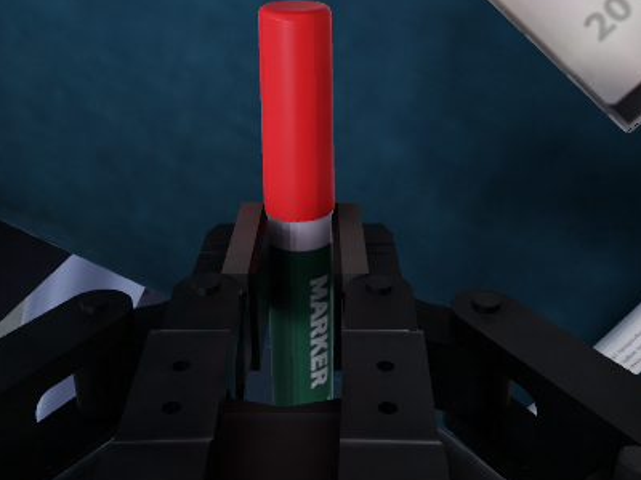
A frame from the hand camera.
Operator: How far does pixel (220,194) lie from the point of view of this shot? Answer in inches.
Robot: About 9.8 in from the camera.
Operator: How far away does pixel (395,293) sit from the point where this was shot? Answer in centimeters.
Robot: The camera is 13.3 cm from pixel (395,293).
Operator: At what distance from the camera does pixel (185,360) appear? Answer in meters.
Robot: It's roughly 0.107 m from the lens.
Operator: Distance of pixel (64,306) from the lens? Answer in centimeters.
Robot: It's about 12.9 cm away.
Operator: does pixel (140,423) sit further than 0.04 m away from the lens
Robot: yes
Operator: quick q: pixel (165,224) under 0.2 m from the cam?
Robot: no
